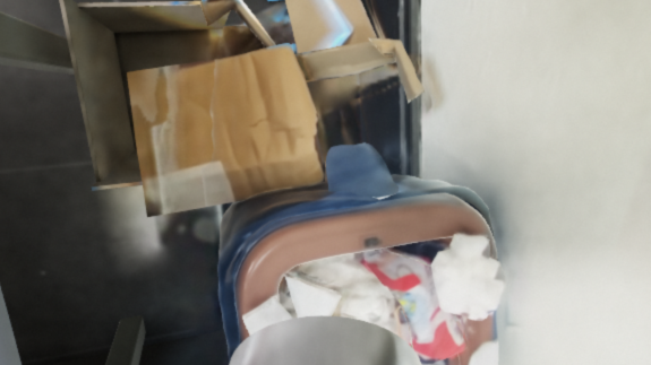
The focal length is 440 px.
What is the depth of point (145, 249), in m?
0.686
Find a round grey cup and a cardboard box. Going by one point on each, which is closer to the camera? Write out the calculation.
Round grey cup: at (327, 352), depth ≈ 7.3 cm
Cardboard box: at (172, 122), depth ≈ 40.4 cm
Comparison: 7.3 < 40.4
Answer: round grey cup
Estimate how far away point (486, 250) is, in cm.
36.6
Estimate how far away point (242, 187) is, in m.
0.426
